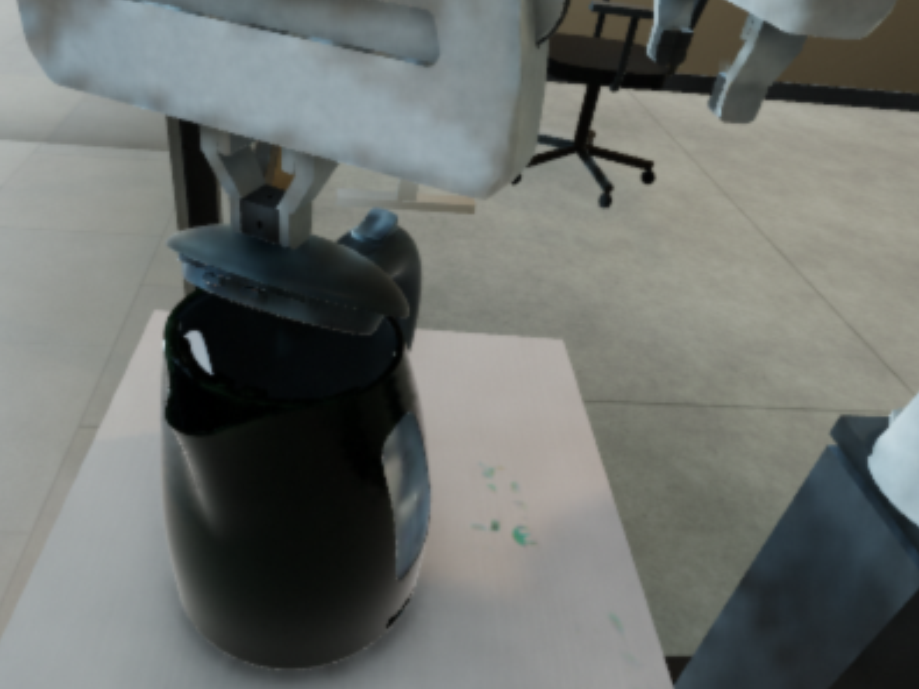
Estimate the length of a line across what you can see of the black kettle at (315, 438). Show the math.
True size ≈ 13.2 cm
Endpoints: (160, 446), (425, 434)
Size in the image = √((425 − 160)² + (446 − 434)²) = 265 px
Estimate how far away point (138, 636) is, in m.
0.43
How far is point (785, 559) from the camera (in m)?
0.69
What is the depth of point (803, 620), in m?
0.66
